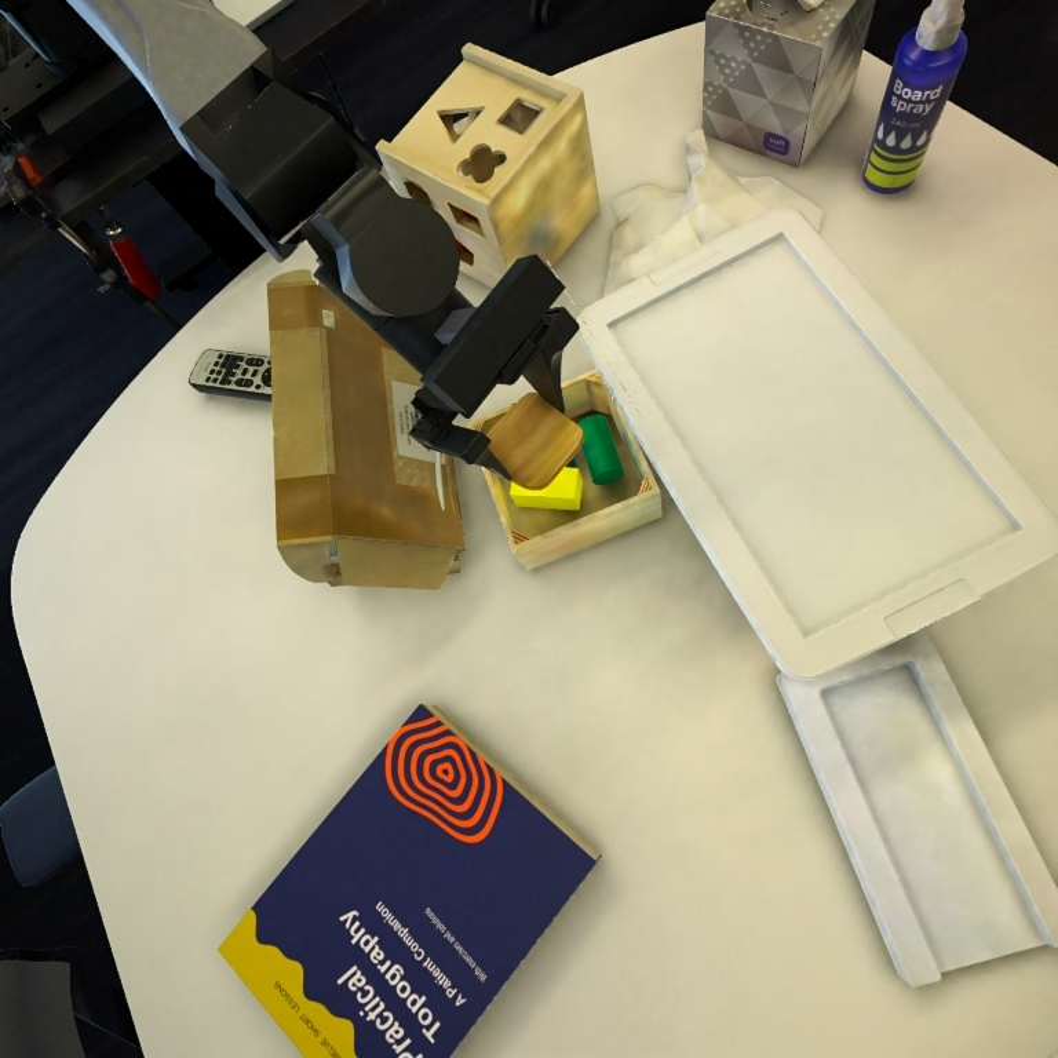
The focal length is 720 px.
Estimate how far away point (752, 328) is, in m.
0.56
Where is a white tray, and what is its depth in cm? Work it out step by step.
Location: (940, 869)
Endpoints: (843, 841), (1001, 775)
Size in pixels = sqrt((1001 - 843)^2 + (841 - 775)^2) = 171 px
True size: about 11.9 cm
Depth = focal length * true size / size in pixels = 720 * 11.9 / 171 = 50.1 cm
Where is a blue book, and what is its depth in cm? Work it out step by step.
Location: (456, 904)
Endpoints: (296, 1047), (518, 779)
Size in pixels = sqrt((518 - 296)^2 + (1047 - 779)^2) = 348 px
True size: about 24.8 cm
Depth = focal length * true size / size in pixels = 720 * 24.8 / 348 = 51.3 cm
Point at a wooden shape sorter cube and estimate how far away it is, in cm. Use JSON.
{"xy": [500, 160], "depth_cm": 79.2}
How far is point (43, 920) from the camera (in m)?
1.42
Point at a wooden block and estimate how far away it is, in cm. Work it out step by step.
Location: (529, 431)
Endpoints: (504, 414), (562, 469)
Size in pixels = sqrt((562 - 504)^2 + (469 - 414)^2) = 80 px
True size: about 6.5 cm
Depth = focal length * true size / size in pixels = 720 * 6.5 / 80 = 58.5 cm
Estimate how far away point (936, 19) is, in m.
0.55
